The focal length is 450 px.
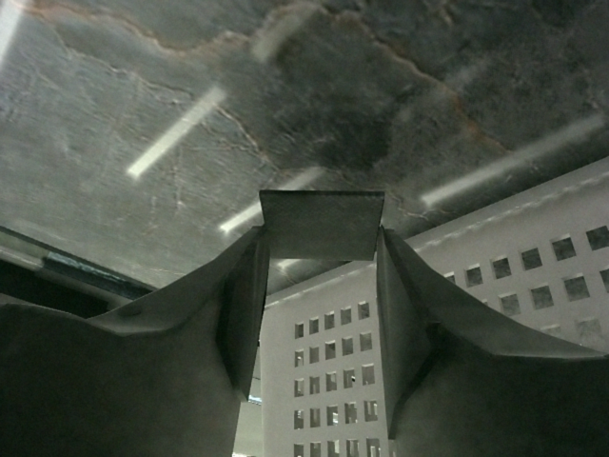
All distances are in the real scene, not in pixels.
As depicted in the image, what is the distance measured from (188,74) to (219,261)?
5.3 cm

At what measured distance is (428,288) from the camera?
0.094 meters

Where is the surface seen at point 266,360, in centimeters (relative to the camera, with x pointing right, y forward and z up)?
(-2.0, 23.7, -7.0)

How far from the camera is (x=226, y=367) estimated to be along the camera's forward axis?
103 millimetres

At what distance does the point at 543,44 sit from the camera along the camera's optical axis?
10.7cm

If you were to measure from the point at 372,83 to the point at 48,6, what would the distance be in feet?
0.272

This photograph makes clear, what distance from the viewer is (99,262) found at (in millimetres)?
220

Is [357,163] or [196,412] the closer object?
[196,412]

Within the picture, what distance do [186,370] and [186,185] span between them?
100 mm

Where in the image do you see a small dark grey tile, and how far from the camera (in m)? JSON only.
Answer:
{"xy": [312, 223], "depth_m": 0.139}

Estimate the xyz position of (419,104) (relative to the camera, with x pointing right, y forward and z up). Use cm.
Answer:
(3.2, 12.5, 3.5)

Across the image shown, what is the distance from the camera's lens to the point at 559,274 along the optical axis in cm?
14.4

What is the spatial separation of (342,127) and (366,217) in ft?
0.093

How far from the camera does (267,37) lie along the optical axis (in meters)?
0.111

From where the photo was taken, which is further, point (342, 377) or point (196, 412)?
point (342, 377)

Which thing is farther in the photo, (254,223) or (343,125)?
(254,223)

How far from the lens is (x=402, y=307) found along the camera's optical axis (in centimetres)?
9.8

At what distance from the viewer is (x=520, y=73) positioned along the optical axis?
115 mm
